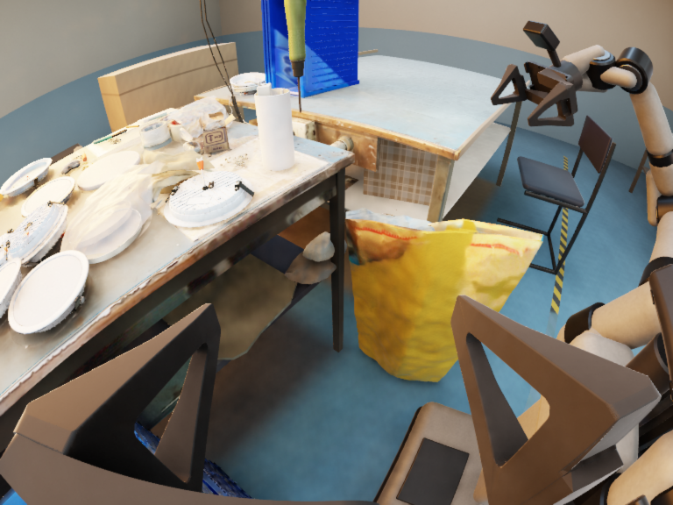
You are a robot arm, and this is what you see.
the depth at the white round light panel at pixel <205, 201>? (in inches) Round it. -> 20 inches
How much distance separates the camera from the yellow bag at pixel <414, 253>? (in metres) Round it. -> 0.73 metres
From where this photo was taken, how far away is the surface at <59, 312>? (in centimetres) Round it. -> 32 centimetres
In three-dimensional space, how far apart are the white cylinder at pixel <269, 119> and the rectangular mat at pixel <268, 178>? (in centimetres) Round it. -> 12 centimetres
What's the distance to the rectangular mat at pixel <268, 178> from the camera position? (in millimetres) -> 619 millimetres
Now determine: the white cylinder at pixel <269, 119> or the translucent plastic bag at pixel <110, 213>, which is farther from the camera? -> the white cylinder
